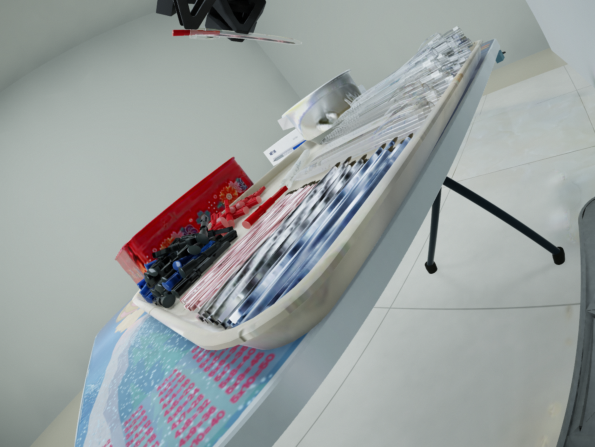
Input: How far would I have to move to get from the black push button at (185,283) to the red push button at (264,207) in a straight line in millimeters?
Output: 89 mm
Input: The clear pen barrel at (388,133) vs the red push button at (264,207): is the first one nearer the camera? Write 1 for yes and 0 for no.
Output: 1
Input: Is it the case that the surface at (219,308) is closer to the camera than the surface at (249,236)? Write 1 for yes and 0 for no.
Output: 1
